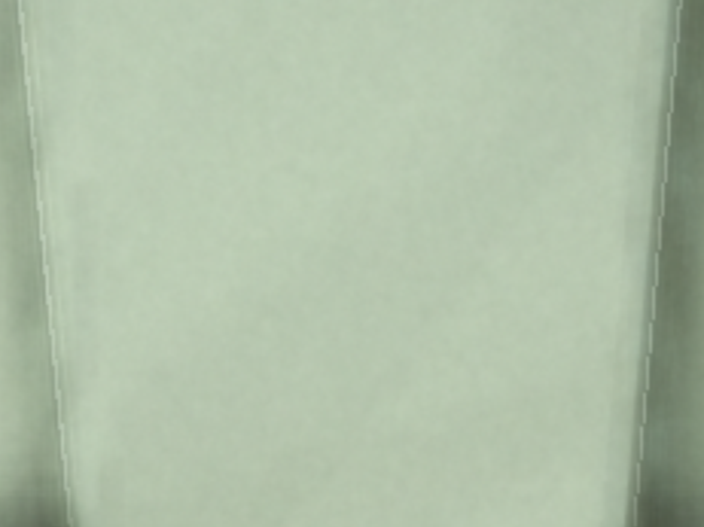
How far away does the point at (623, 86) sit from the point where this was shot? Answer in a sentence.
The depth of the point at (623, 86) is 3.9 inches.

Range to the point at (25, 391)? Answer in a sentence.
The range from the camera to the point at (25, 391) is 4.6 inches.

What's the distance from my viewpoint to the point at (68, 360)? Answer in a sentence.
In this image, the depth of the point at (68, 360) is roughly 4.2 inches.

